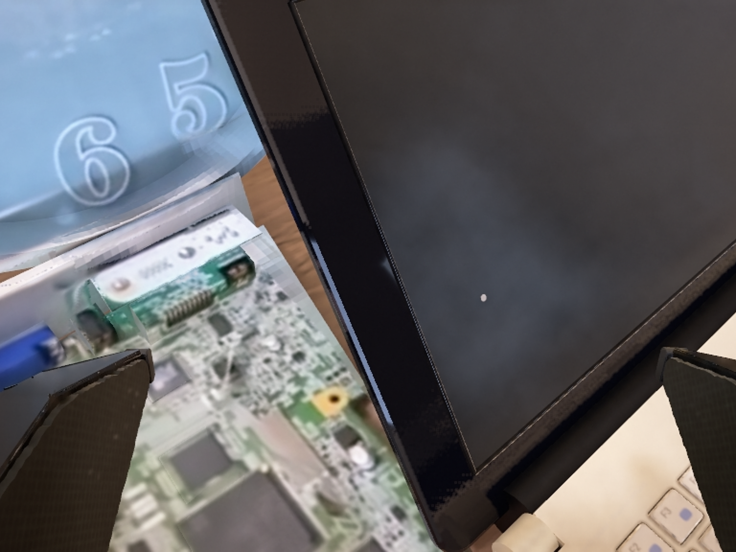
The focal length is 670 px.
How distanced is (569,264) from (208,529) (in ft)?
0.430

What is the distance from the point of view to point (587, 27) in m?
0.199

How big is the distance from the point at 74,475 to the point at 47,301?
6.64 inches

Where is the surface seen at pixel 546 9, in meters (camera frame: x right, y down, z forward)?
(0.050, -0.075, 0.189)

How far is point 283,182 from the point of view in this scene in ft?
0.480

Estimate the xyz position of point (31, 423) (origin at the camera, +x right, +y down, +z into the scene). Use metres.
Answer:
(-0.037, 0.016, 0.072)

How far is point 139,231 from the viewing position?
24.2 centimetres

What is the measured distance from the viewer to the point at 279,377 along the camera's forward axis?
23.1cm

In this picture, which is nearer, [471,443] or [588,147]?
[471,443]

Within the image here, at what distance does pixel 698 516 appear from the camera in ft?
0.597

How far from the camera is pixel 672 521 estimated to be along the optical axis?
0.180m

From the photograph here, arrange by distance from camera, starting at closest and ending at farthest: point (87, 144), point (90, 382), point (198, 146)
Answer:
point (90, 382) → point (87, 144) → point (198, 146)

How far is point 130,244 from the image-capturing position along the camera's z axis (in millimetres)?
243

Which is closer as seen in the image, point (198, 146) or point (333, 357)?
point (333, 357)

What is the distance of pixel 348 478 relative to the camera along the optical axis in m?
0.206

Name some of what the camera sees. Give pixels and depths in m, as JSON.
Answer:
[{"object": "white laptop keyboard", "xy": [679, 522], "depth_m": 0.180}, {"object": "white keyboard bezel", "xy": [590, 516], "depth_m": 0.180}]

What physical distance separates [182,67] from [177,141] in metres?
0.029

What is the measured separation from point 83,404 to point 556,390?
0.148 m
